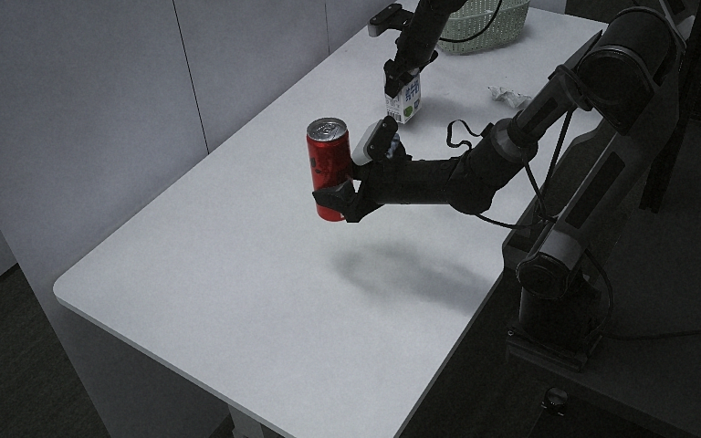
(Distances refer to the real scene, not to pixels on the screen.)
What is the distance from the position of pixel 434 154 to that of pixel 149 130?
0.503m

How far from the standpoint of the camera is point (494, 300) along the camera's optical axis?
6.528 feet

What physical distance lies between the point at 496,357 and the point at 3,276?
4.917 ft

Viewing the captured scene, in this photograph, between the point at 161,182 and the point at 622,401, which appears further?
the point at 161,182

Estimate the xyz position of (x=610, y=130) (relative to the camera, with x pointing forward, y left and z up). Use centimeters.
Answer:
(252.1, -92.7, 31.5)

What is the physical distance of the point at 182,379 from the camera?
1525 millimetres

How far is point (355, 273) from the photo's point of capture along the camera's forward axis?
108.6cm

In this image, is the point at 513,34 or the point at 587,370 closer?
the point at 587,370

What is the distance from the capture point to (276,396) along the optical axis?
3.066ft

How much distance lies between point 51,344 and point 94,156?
1070 millimetres

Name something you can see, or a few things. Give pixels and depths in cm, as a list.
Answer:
- white crumpled tissue (505,92): 137.6 cm
- red drink can (332,131): 93.0 cm

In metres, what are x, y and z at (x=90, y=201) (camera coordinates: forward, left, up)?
(1.129, 0.415, 0.028)

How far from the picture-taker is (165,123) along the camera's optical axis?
1.209 m

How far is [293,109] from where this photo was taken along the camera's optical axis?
141.7 cm

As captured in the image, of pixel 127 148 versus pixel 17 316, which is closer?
pixel 127 148

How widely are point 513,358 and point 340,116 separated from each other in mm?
639

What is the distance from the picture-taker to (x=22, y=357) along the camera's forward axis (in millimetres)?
1945

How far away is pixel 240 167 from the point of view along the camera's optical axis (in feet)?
4.241
